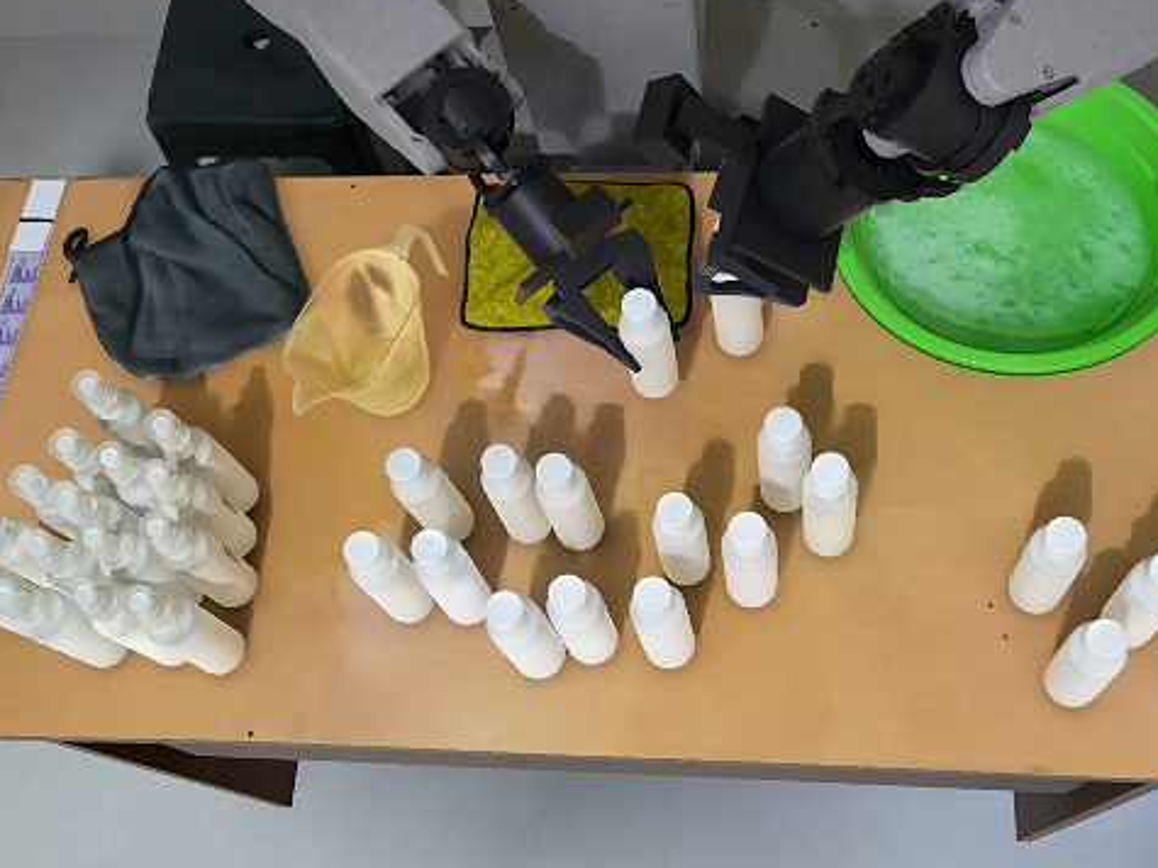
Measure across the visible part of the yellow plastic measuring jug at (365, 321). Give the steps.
Physical size ≈ 10.0 cm
Edge pixels: (302, 311), (423, 332)
Apparent size = √((423 - 302)² + (332 - 311)²) = 123 px
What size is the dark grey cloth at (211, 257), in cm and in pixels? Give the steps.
Physical size ≈ 18.8 cm
Edge pixels: (87, 309), (287, 226)
Apparent size = √((287 - 87)² + (309 - 226)²) = 217 px
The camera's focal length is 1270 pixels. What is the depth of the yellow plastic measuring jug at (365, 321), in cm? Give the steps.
Distance from the camera = focal length × physical size / apparent size = 1270 × 10.0 / 123 = 103.3 cm
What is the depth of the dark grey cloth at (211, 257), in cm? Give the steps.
Distance from the camera = focal length × physical size / apparent size = 1270 × 18.8 / 217 = 110.0 cm
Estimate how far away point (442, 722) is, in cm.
94.2
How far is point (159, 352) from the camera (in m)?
1.088
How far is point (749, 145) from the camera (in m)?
0.697
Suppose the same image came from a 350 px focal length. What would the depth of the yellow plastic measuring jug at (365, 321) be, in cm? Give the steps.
Distance from the camera = focal length × physical size / apparent size = 350 × 10.0 / 123 = 28.5 cm
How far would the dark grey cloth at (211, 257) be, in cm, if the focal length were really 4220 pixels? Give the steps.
Distance from the camera = focal length × physical size / apparent size = 4220 × 18.8 / 217 = 365.6 cm
